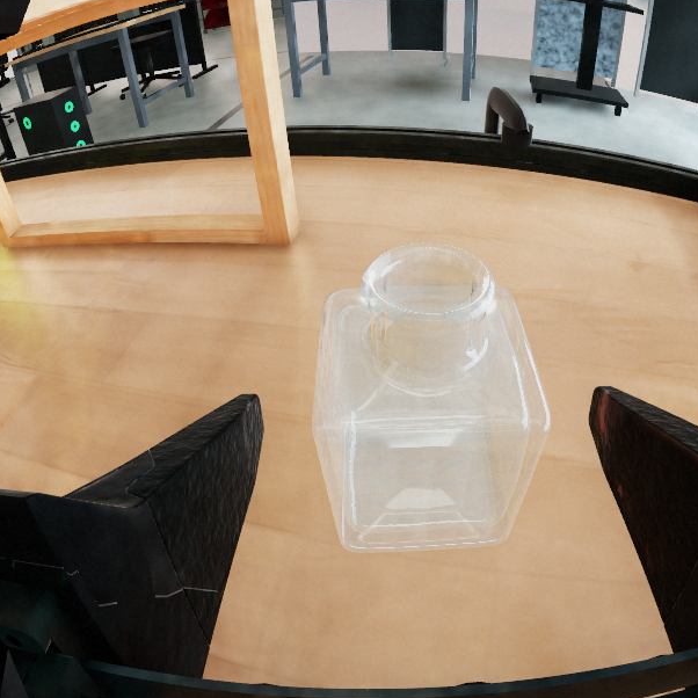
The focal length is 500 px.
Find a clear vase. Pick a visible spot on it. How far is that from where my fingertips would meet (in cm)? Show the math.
Where the fingertips would meet: at (429, 413), depth ~ 11.8 cm
Clear vase: at (436, 423), depth ~ 10.5 cm
Ahead = object depth - fingertip depth = 10.5 - 11.8 = -1.3 cm
Right of the fingertips ~ 0.0 cm
Down from the fingertips ~ 0.1 cm
Total distance = sqrt(ahead**2 + right**2 + down**2) = sqrt((-1.3)**2 + 0.0**2 + 0.1**2) = 1.3 cm
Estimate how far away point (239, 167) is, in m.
0.35
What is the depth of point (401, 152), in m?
0.34
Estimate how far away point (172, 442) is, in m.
0.09
